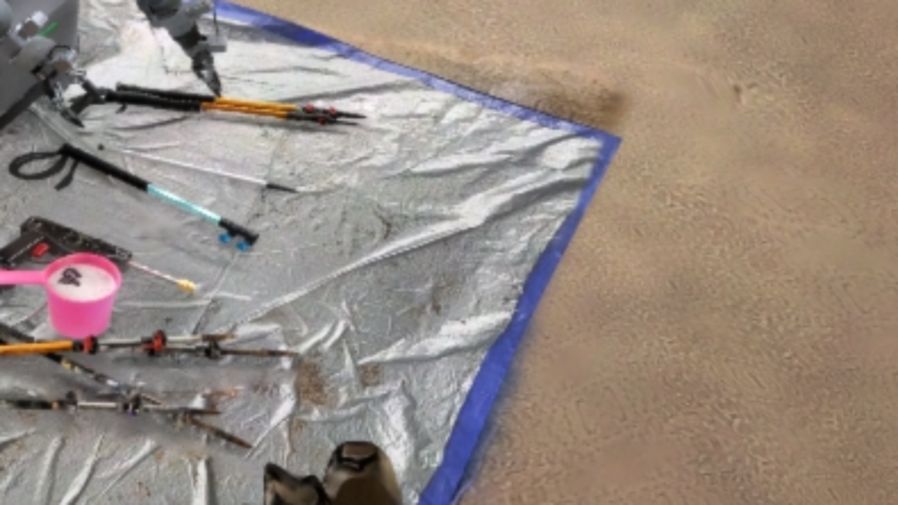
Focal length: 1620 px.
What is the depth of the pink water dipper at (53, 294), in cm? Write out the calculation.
Real span ≈ 13.2 cm
Opposite edges: (48, 266), (60, 333)
Span in pixels = √((60 − 48)² + (333 − 266)²) = 68 px
Depth = focal length × real span ÷ span in pixels = 1620 × 13.2 ÷ 68 = 314.5 cm
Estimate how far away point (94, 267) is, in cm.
318.6
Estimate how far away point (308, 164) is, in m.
3.729
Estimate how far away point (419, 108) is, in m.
3.990
